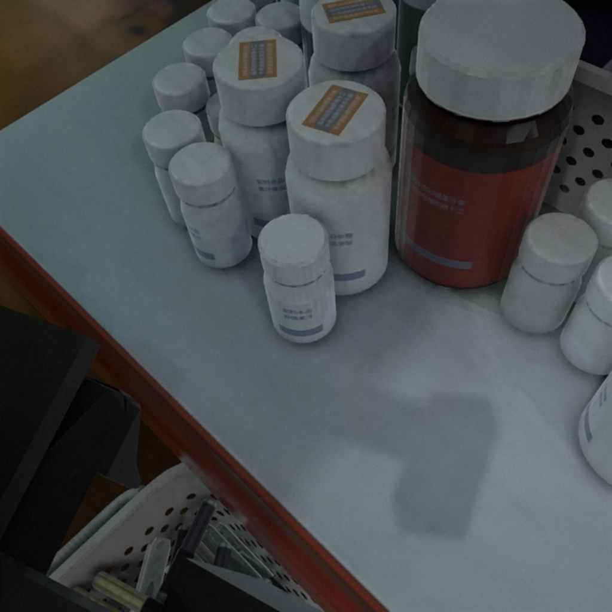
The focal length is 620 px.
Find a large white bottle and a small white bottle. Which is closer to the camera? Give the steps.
Large white bottle: pixel (320, 120), depth ≈ 23.6 cm
Small white bottle: pixel (213, 238), depth ≈ 29.9 cm
Compare the depths: 23.6 < 29.9
Closer to the camera: large white bottle
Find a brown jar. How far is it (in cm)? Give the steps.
Pixel: (463, 205)
Endpoints: (398, 174), (546, 189)
Size in pixels = √((546 − 398)² + (189 − 174)²) = 149 px
True size ≈ 6.2 cm
Depth = focal length × true size / size in pixels = 620 × 6.2 / 149 = 25.8 cm
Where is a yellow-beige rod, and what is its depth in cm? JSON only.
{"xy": [104, 585], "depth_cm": 32.1}
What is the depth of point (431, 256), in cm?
28.8
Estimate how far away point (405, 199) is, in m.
0.28
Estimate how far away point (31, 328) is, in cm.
13.5
